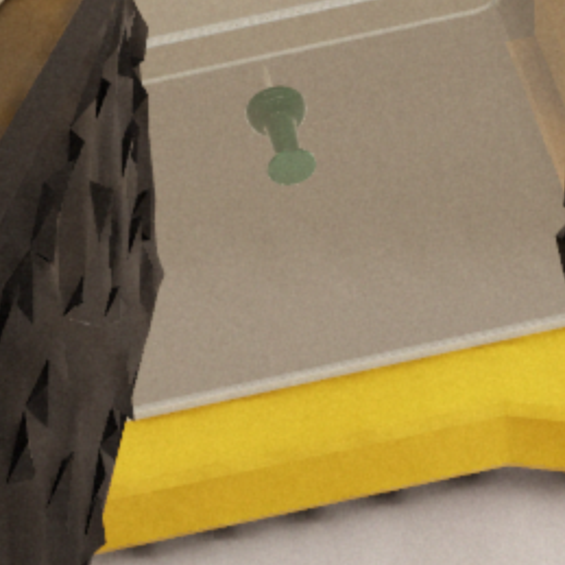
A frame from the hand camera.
Point (x=155, y=446) closer than point (x=97, y=317)?
Answer:
no
So how far away from us is point (x=99, y=88) in this picture?
Answer:
7.4 centimetres
Range to point (x=75, y=260)?
Answer:
6.7 centimetres
